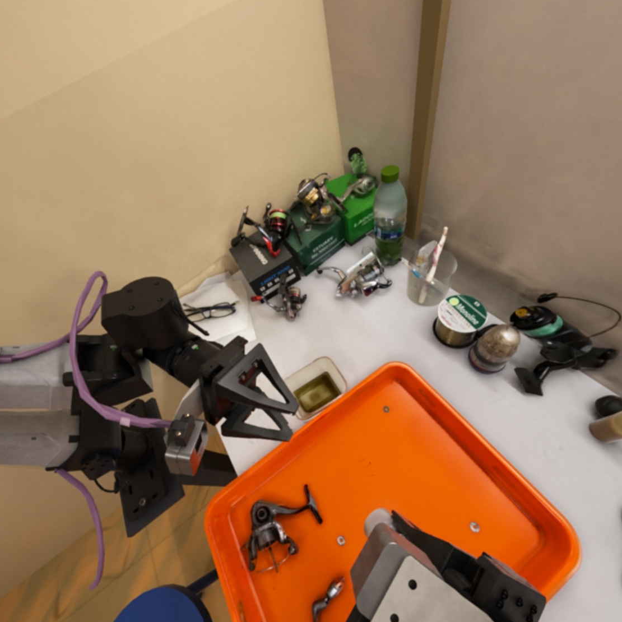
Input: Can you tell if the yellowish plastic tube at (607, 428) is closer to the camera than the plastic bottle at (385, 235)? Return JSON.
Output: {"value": true}
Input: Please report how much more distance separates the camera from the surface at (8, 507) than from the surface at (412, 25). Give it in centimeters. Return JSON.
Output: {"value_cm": 39.5}
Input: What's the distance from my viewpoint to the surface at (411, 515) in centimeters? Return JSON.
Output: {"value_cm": 39.7}
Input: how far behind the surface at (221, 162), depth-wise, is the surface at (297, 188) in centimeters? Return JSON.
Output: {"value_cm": 14.7}
